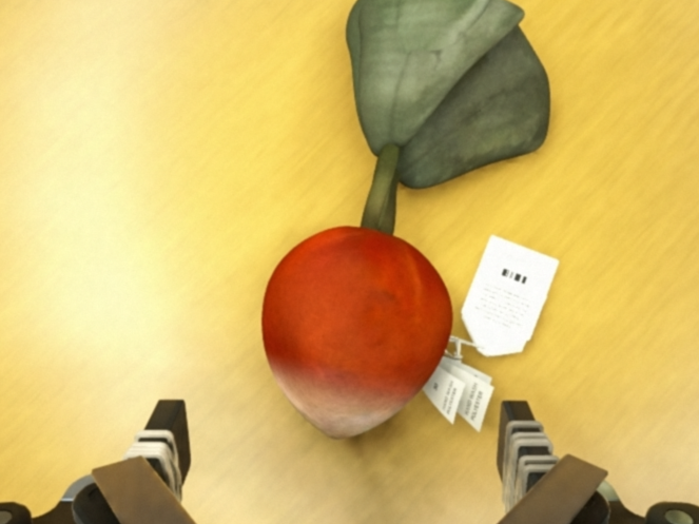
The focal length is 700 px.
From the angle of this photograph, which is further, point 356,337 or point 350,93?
point 350,93

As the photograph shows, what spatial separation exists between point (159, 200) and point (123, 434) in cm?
10.6

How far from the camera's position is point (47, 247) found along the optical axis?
319 mm

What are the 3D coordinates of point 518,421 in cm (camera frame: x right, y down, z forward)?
(4.2, 4.0, 17.3)

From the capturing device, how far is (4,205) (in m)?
0.323

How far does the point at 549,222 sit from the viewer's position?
321 mm

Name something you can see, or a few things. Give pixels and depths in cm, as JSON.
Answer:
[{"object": "red plush toy", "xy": [357, 303], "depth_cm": 23.8}]

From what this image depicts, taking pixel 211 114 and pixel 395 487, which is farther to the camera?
pixel 211 114

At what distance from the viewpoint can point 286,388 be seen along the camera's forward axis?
25.9cm

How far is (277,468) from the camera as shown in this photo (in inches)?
11.79

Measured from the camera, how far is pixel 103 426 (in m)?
0.303

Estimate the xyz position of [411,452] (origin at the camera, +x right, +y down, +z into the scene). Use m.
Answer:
(0.027, 0.083, 0.301)

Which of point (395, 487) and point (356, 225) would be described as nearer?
point (395, 487)

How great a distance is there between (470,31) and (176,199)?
0.490 ft

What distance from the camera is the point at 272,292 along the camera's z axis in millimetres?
256

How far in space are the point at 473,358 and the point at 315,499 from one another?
0.301ft

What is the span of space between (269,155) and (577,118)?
5.75 inches

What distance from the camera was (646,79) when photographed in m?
0.335
